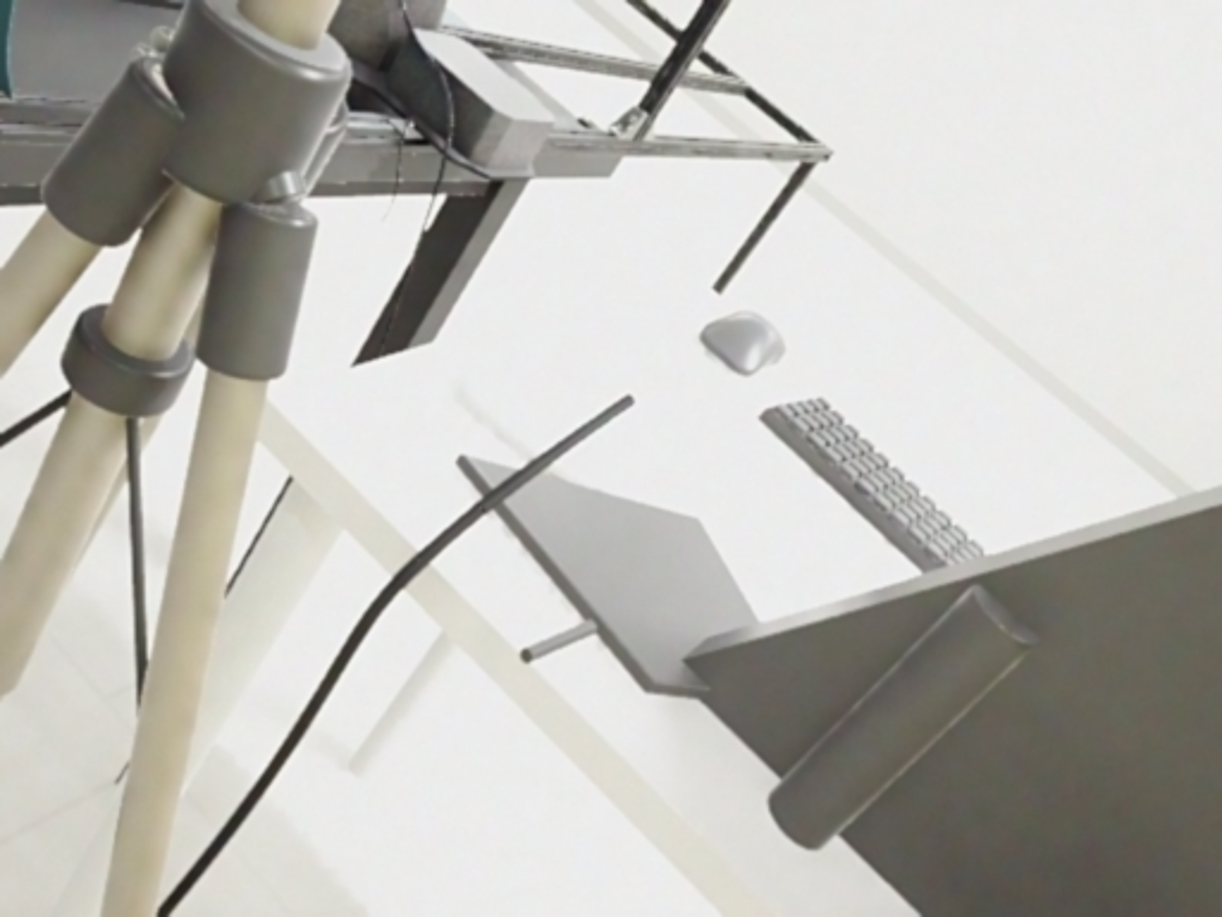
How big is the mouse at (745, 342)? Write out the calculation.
Actual span ≈ 6.0 cm
Opposite edges: (721, 317), (770, 367)
Span in the image = sqrt((770 - 721)^2 + (367 - 317)^2) = 70 px
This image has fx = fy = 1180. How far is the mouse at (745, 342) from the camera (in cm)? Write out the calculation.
Depth = focal length * actual span / span in the image = 1180 * 6.0 / 70 = 101.1 cm
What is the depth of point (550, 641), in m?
0.56
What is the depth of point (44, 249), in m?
0.46
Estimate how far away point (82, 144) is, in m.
0.44
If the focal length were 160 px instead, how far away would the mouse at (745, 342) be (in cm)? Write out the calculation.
Depth = focal length * actual span / span in the image = 160 * 6.0 / 70 = 13.7 cm
